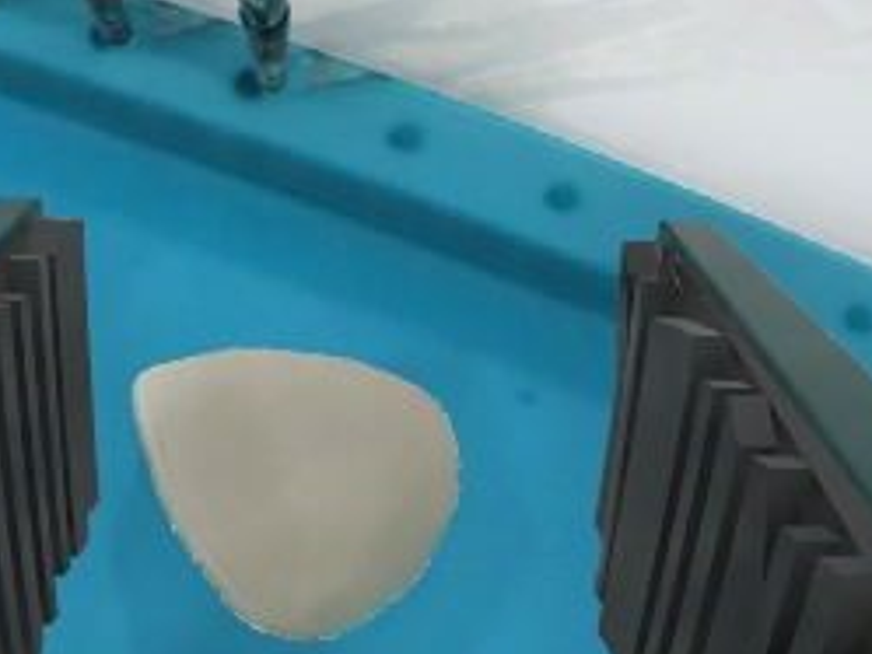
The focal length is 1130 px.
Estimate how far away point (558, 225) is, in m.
0.10
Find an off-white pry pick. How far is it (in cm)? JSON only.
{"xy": [313, 529], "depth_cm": 9.9}
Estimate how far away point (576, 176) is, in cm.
9.8
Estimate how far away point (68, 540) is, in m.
0.08
